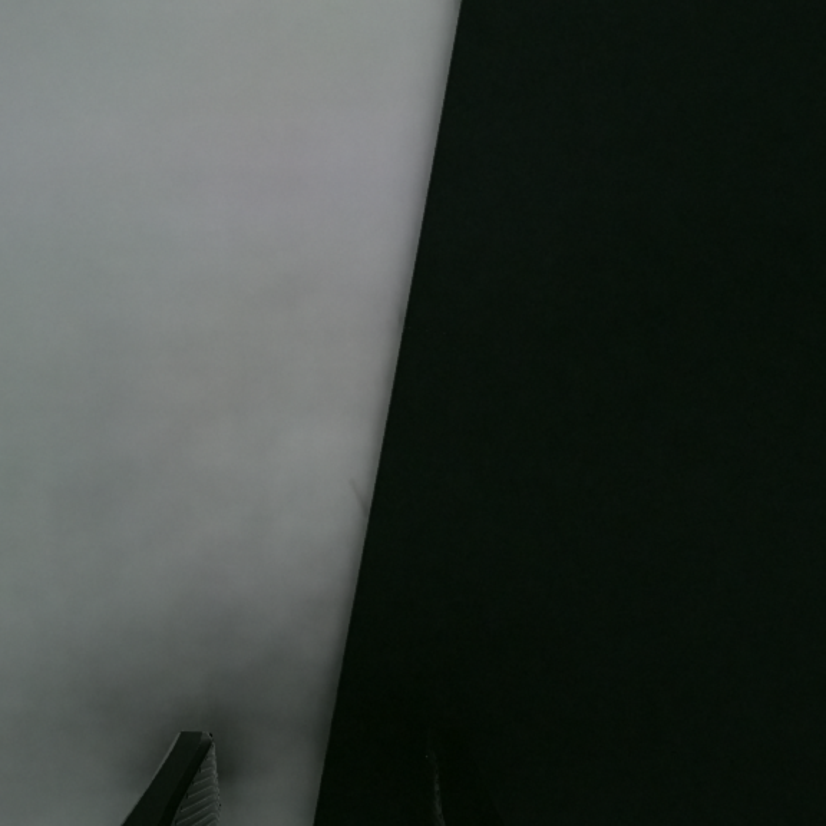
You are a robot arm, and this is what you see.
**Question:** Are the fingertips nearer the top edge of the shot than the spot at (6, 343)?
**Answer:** no

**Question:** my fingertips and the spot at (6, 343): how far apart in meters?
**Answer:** 0.100 m

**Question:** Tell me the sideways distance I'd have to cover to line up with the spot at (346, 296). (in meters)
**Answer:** right by 0.005 m

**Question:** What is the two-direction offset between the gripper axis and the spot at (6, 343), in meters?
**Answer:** left by 0.059 m / up by 0.078 m

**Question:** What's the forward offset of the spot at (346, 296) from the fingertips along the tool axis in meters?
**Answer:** 0.033 m

